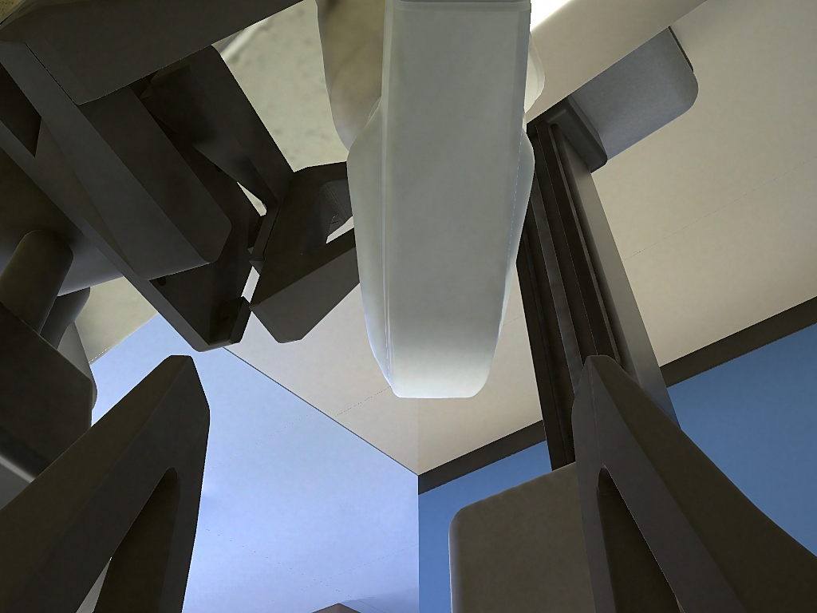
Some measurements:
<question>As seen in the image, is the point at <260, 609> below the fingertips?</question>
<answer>Yep.</answer>
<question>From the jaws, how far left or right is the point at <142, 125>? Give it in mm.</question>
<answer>Left 64 millimeters.</answer>
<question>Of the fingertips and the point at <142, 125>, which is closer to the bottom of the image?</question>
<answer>The fingertips.</answer>
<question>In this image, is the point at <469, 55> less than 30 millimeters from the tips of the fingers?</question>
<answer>Nope.</answer>
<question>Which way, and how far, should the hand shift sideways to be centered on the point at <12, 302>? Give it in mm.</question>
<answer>Left 93 millimeters.</answer>
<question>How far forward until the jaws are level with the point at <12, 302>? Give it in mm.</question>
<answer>54 millimeters.</answer>
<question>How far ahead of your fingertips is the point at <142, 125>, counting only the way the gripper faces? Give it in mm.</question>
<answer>88 millimeters.</answer>
